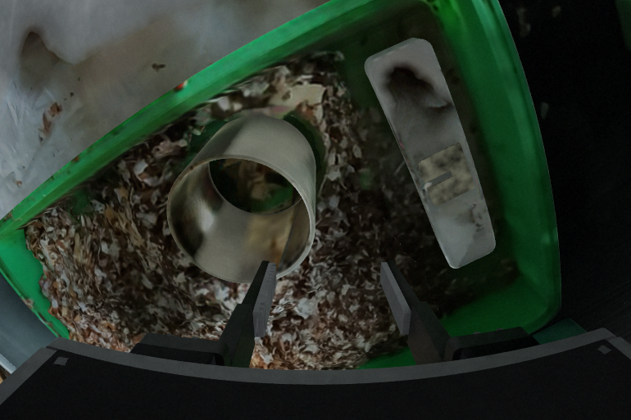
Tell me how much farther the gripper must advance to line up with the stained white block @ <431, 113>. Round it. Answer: 9 centimeters.
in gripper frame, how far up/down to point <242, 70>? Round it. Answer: Up 11 centimeters.
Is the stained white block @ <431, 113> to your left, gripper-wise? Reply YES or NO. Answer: NO.
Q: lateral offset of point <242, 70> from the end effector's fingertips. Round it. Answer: Left 5 centimeters.
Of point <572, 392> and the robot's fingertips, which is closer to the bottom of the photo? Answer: Point <572, 392>.
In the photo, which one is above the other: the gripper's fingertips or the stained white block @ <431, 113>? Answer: The stained white block @ <431, 113>.
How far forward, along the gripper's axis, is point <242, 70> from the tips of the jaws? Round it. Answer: 5 centimeters.
